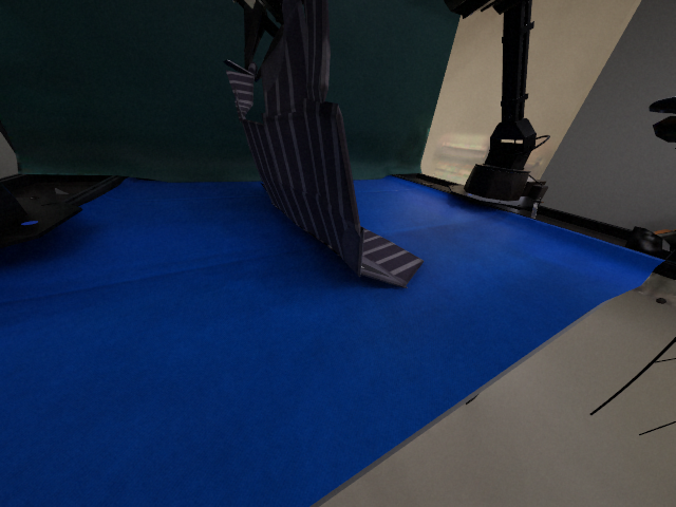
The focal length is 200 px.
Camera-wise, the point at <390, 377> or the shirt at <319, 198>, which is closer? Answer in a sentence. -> It's the point at <390, 377>.
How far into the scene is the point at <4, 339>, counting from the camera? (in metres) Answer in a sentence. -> It's roughly 0.152 metres from the lens.
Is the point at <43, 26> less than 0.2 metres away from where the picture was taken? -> nope
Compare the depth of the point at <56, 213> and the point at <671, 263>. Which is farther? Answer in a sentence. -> The point at <671, 263> is farther.
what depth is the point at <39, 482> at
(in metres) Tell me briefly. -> Roughly 0.096 metres from the viewpoint.
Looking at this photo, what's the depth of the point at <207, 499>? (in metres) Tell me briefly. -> Depth: 0.096 metres.
